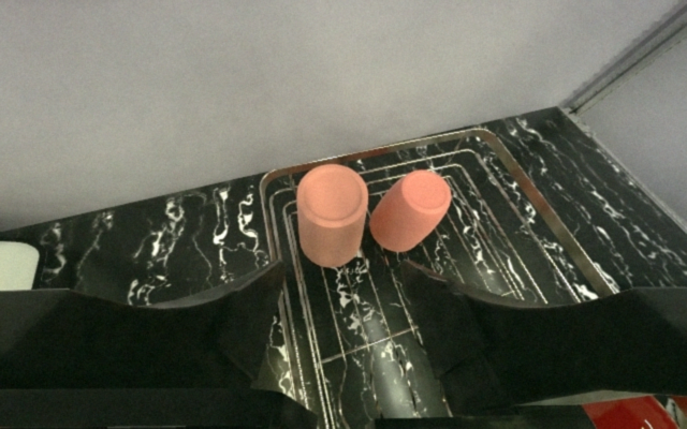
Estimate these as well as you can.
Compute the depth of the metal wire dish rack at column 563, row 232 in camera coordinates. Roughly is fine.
22 cm.

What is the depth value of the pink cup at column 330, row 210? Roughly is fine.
16 cm.

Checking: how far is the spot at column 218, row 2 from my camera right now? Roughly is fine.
17 cm.

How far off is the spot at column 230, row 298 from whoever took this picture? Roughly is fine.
8 cm.

